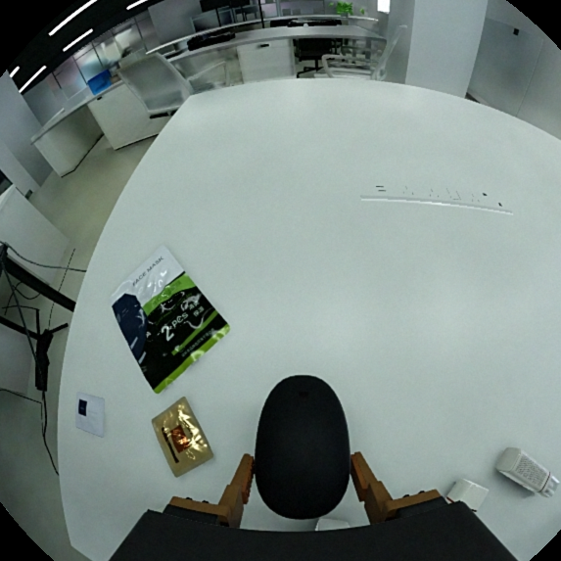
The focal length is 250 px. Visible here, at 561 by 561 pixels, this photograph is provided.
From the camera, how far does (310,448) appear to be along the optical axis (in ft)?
0.38

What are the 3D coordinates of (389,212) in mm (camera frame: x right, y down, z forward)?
(144, -92, 302)

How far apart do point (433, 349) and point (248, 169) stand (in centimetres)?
36.5

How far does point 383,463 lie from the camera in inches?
6.84

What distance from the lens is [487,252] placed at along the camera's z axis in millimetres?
257

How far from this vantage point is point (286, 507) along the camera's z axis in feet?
0.32

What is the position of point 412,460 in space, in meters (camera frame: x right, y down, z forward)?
(0.125, 0.172, 0.169)

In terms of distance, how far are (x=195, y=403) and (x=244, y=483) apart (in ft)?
0.46

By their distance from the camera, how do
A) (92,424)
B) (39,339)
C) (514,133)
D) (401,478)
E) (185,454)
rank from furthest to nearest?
(39,339), (514,133), (92,424), (185,454), (401,478)

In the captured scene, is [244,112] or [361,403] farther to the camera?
[244,112]

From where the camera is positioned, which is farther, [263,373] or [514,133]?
[514,133]

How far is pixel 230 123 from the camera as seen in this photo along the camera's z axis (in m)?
0.47

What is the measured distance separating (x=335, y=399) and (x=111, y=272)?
35.6 cm

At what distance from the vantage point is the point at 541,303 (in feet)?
0.68

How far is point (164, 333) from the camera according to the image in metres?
0.26

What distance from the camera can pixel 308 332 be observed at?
24.5cm

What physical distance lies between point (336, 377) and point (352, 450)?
7.5 cm

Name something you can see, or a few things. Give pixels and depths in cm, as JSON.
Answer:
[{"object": "black computer mouse", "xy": [307, 405], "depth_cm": 13.4}, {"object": "face mask packet", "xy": [163, 337], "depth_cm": 25.5}, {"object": "white cosmetic bottle", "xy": [507, 461], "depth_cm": 12.6}, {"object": "small white sample packet", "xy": [89, 416], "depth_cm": 22.0}, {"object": "gold sachet", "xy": [178, 450], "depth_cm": 19.5}]
